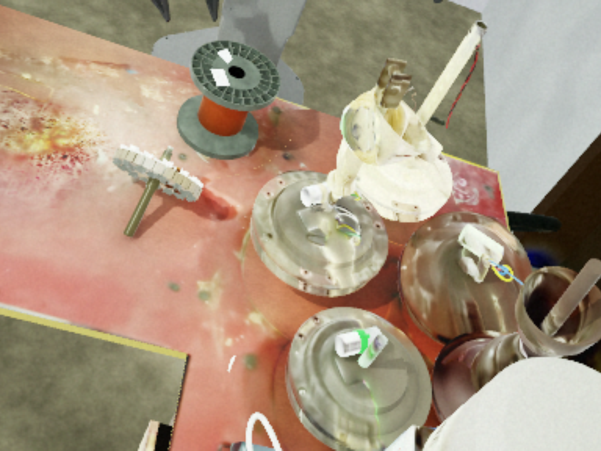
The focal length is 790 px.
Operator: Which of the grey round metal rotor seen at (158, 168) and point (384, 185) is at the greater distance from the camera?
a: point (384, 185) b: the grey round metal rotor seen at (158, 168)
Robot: a: point (384, 185)
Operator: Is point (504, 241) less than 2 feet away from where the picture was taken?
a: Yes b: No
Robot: b: No
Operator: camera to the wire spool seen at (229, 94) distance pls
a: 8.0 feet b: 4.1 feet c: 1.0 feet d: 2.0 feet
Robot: b: 4.1 feet
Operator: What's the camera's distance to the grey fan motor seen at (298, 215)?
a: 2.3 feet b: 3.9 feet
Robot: b: 3.9 feet
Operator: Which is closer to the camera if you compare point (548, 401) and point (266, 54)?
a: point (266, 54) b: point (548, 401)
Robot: b: point (548, 401)
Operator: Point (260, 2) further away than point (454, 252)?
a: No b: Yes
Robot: b: Yes
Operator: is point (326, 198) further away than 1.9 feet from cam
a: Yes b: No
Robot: a: Yes
